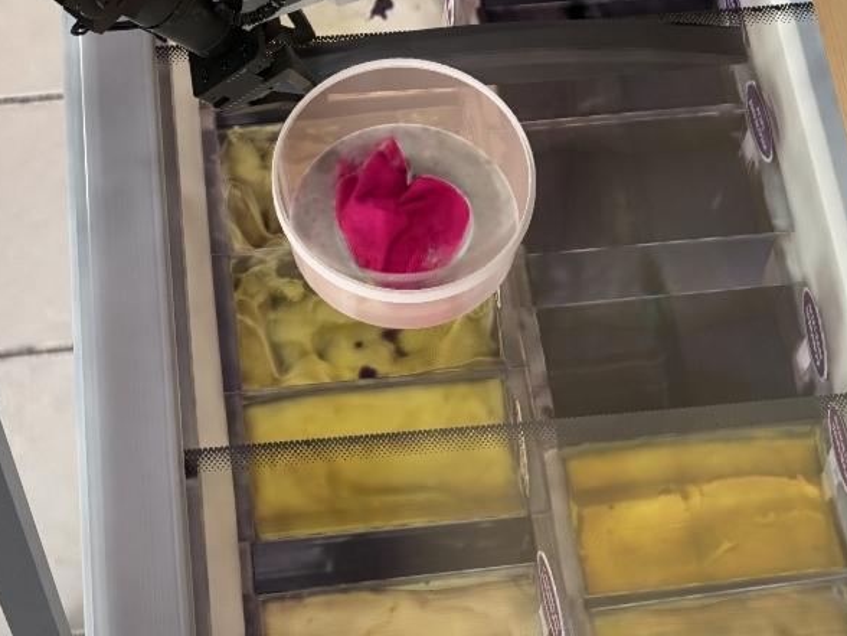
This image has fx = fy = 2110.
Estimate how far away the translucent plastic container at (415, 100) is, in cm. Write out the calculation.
Physical size ≈ 19.0 cm
Opposite edges: (404, 59), (404, 328)
Size in pixels = 328 − 59 = 269 px
Distance from the camera = focal length × physical size ÷ size in pixels = 2110 × 19.0 ÷ 269 = 149.0 cm
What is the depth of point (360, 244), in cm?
145.0
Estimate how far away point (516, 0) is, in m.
2.187
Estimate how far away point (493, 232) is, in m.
1.477
